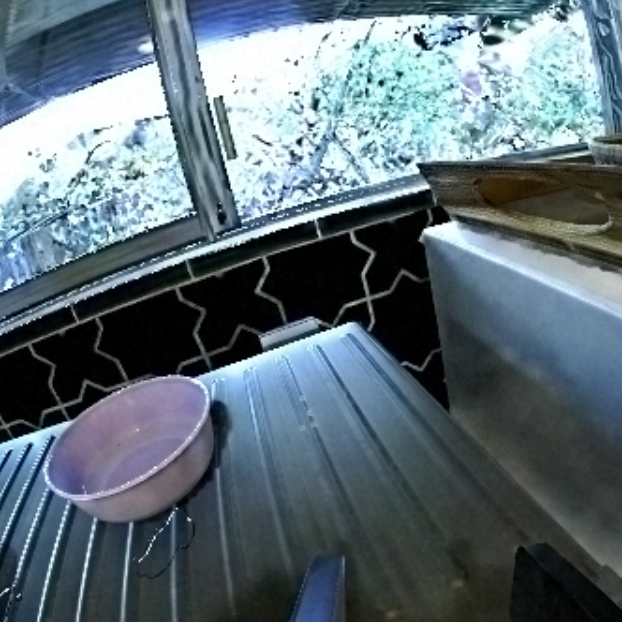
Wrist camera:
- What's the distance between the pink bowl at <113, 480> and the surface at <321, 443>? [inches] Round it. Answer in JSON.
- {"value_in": 6}
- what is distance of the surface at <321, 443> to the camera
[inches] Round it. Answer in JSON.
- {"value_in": 9}
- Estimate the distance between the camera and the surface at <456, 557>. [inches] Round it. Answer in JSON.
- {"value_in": 5}
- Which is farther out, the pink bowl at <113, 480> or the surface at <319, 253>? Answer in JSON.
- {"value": "surface at <319, 253>"}
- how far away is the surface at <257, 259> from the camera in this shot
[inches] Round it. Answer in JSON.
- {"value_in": 19}
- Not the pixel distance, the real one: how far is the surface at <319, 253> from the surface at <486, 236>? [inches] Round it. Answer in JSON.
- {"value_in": 8}
